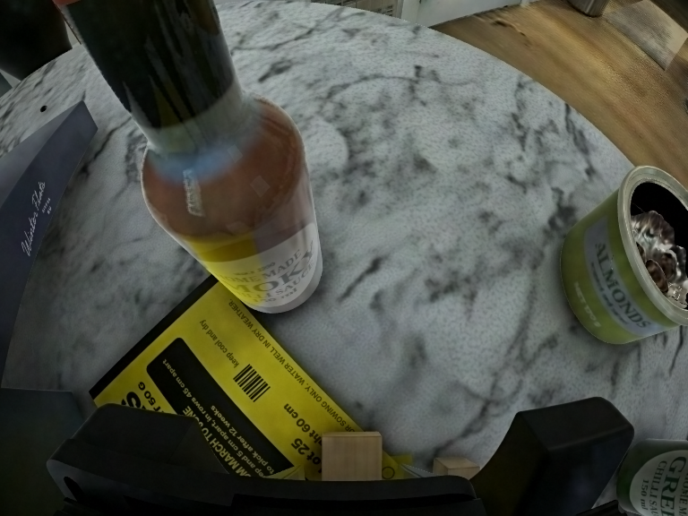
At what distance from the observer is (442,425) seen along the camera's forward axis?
0.502 ft

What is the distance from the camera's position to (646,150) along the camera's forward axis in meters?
1.172

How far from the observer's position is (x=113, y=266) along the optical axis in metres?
0.180

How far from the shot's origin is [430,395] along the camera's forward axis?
158 mm

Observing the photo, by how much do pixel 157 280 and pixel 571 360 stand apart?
0.774 feet

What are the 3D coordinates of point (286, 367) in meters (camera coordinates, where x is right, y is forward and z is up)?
(-0.027, 0.158, -0.051)

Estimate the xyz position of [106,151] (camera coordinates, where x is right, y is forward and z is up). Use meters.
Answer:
(-0.176, 0.211, 0.079)

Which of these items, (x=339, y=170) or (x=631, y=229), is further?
(x=339, y=170)

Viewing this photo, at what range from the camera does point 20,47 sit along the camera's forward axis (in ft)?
0.929

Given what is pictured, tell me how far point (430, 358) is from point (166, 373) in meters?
0.132

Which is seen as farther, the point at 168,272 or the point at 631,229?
the point at 168,272

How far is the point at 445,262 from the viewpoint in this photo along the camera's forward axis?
0.598 ft

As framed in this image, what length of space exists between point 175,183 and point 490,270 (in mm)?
162

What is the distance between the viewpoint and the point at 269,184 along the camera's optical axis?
0.081 metres

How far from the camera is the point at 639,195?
0.503 ft

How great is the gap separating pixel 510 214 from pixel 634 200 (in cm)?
8.3
